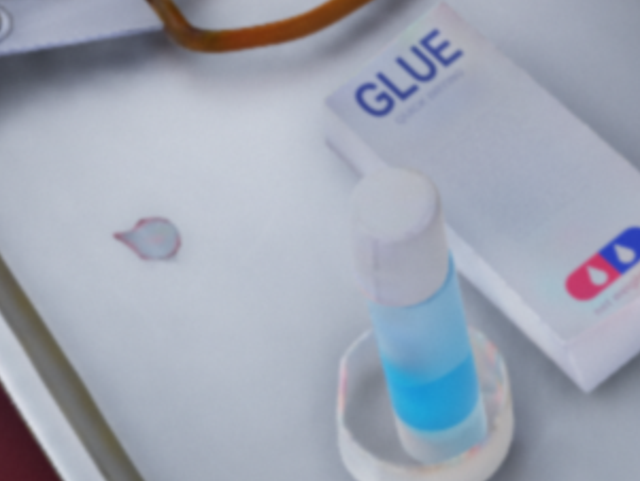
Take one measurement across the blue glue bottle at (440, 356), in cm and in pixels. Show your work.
True span ≈ 2.1 cm
Edge pixels: (385, 370), (471, 349)
Span in the image = √((471 - 385)² + (370 - 349)²) = 89 px
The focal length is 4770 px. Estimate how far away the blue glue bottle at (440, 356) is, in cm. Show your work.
Depth = focal length × true span / span in the image = 4770 × 2.1 / 89 = 112.6 cm
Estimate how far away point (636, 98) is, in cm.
121.8
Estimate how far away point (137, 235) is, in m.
1.21
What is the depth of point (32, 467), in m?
1.18
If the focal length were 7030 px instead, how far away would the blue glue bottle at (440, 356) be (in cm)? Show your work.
Depth = focal length × true span / span in the image = 7030 × 2.1 / 89 = 165.9 cm
